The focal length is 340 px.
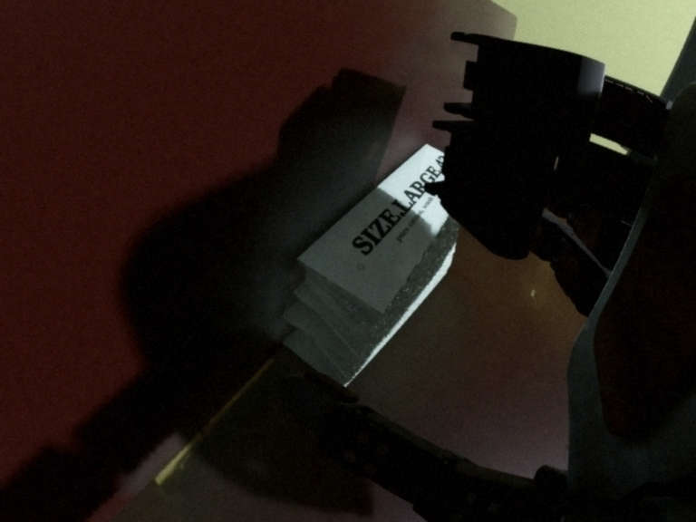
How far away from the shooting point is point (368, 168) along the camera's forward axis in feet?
0.467

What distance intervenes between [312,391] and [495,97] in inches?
3.98

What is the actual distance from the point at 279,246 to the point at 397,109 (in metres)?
0.077

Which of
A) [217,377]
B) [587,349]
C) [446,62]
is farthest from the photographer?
[446,62]

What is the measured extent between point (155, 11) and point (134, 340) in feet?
0.234

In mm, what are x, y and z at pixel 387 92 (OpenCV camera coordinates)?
(15, -63, 115)

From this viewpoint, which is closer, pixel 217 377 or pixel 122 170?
pixel 122 170

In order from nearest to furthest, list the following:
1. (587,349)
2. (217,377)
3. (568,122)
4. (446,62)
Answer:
(568,122) < (587,349) < (217,377) < (446,62)

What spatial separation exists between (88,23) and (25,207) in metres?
0.027

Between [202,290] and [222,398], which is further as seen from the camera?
[222,398]

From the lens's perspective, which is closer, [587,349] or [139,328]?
[139,328]

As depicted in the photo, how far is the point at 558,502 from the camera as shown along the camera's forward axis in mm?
64

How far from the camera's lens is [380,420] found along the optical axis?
105 millimetres

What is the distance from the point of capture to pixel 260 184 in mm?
84

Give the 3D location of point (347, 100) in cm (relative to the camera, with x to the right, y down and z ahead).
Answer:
(0.0, -5.0, 9.6)

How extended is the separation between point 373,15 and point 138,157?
75mm

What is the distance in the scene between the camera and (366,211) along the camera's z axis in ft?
0.483

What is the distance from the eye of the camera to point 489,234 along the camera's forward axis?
65 millimetres

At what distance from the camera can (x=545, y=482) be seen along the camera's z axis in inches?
3.14

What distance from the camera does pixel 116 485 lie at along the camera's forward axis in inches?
3.46

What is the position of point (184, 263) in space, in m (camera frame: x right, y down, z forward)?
(-0.039, 0.001, 0.074)

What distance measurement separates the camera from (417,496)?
0.083m
